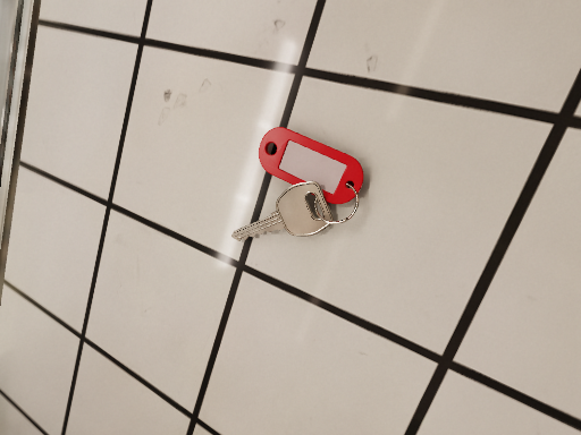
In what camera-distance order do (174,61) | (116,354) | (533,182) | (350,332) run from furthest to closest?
(116,354)
(174,61)
(350,332)
(533,182)

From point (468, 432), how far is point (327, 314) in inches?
2.78

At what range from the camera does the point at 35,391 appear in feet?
0.61

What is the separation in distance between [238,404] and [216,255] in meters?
0.08

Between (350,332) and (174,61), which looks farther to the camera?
(174,61)

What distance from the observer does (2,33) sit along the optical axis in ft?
0.57

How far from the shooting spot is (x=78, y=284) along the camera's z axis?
0.16 metres

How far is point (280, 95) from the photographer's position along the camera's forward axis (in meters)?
0.11

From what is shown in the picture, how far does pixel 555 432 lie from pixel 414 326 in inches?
2.27

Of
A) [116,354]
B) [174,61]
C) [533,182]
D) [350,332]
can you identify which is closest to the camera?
[533,182]

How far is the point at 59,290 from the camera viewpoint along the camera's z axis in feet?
0.56

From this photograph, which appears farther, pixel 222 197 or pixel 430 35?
pixel 222 197

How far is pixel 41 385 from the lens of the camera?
184 mm

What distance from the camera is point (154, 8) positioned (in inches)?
5.16

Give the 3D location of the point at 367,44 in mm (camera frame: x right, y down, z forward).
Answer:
(32, -73, 99)

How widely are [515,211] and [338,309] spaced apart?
3.11 inches

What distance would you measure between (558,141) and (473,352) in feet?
0.28

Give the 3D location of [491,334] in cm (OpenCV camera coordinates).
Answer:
(7.8, 4.6, 9.1)

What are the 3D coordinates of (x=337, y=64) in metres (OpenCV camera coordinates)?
(0.021, -0.068, 0.103)

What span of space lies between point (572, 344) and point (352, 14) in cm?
15.3

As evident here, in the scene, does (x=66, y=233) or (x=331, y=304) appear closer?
(x=331, y=304)

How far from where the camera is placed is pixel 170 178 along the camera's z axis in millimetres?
134

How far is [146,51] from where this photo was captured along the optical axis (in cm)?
13.4
